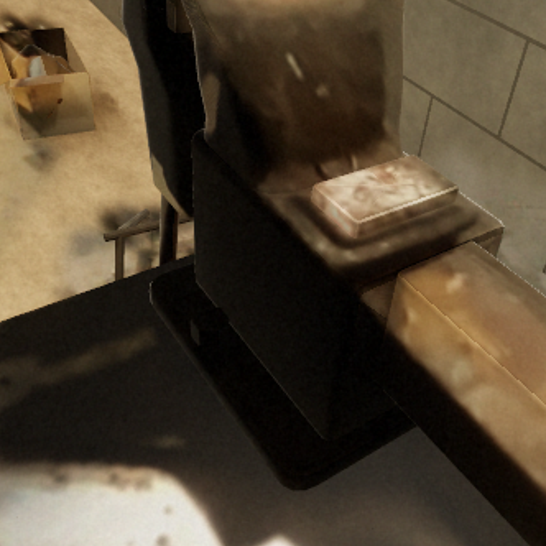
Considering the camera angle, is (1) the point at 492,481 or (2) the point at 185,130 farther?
(2) the point at 185,130

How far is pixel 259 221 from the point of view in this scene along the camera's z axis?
0.856 ft

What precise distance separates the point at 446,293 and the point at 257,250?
8.4 centimetres

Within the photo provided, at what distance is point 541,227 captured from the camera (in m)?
1.226

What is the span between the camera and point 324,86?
25.4cm

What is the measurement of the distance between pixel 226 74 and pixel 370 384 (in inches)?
5.20

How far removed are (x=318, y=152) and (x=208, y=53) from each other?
0.056 m

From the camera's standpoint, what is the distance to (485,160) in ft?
4.272

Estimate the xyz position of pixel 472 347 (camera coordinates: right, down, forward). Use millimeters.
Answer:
(64, 24, 205)

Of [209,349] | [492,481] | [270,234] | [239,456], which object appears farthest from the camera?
[209,349]

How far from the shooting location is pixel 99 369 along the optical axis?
318 millimetres

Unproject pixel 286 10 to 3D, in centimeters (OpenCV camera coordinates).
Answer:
(0.6, -9.8, 24.3)

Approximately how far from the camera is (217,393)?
302mm

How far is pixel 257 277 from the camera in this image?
279 millimetres

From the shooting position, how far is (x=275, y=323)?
0.278 metres

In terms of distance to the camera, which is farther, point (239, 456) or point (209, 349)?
point (209, 349)

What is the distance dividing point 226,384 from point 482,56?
112.6cm
